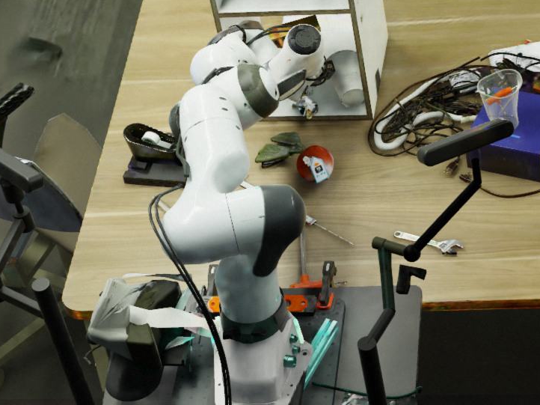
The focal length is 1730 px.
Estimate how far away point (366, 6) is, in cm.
377.3
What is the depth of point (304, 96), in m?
3.904
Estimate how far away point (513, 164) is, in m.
3.614
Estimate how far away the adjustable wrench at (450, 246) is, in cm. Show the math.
Physical size ~ 6.1 cm
Edges: (433, 246), (462, 246)
Size in pixels = 462 - 433 = 29 px
Distance from the camera = focal length * physical size / size in pixels = 1730 * 6.1 / 29 = 363.9 cm
